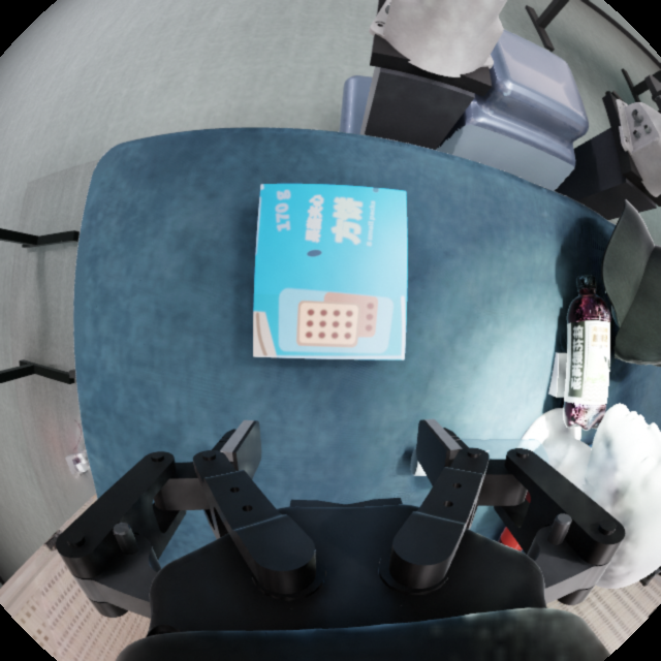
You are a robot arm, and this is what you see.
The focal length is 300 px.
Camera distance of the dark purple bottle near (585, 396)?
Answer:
about 26.1 cm
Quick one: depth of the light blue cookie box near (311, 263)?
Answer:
about 25.6 cm
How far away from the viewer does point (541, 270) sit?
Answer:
about 31.4 cm
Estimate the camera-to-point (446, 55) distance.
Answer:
about 23.4 cm
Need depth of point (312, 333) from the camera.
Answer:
about 26.2 cm
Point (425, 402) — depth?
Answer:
about 32.4 cm
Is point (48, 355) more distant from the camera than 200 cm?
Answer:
nope
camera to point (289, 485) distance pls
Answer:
about 33.0 cm
